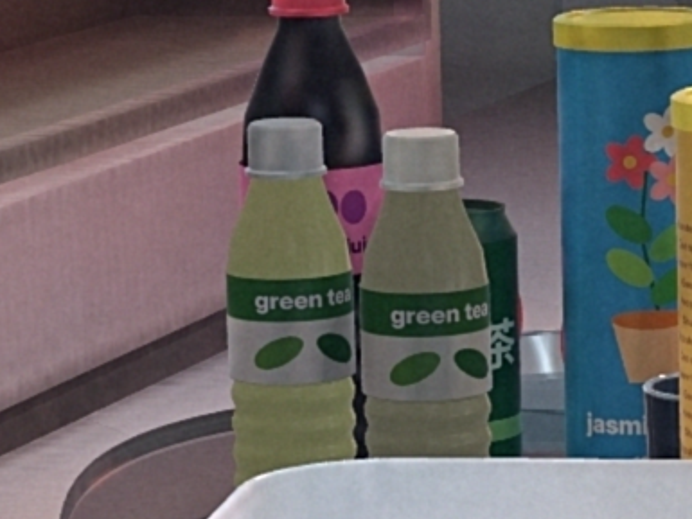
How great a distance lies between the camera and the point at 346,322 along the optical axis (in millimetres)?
1952

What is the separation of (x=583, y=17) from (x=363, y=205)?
12.5cm

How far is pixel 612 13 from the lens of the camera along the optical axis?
6.676 ft

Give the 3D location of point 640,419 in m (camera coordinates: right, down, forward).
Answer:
(0.122, 0.066, 2.005)

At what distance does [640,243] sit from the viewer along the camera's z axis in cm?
199.3

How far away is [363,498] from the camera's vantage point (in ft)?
5.625

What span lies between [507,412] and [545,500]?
0.327 m

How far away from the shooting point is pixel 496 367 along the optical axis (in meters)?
2.024

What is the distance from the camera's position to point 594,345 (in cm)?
200.7

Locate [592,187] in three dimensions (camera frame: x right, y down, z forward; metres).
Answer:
(0.102, -0.030, 1.996)

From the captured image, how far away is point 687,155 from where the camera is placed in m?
1.750

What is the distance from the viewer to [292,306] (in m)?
1.938

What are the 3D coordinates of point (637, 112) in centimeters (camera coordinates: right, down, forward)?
(11.9, -6.0, 198.4)

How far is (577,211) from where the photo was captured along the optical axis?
2.004 m

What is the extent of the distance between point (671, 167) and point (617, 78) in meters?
0.044
